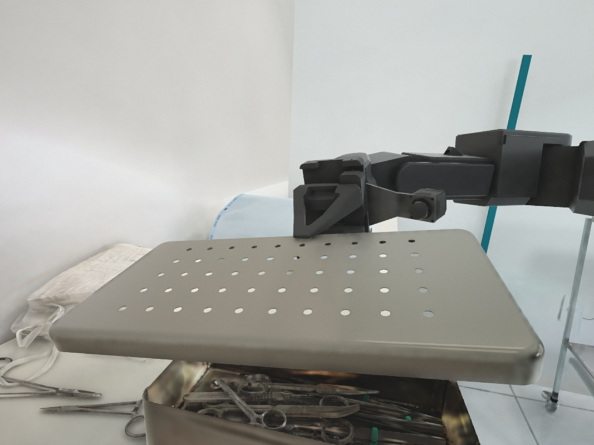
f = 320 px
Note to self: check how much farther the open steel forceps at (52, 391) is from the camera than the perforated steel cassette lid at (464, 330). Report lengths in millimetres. Just about 192 mm.
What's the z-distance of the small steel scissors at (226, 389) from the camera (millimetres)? The small steel scissors at (226, 389) sits about 330 mm away.
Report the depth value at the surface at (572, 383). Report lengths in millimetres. Roughly 1432 mm from the viewpoint.
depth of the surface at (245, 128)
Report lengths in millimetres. That's 1076 mm.
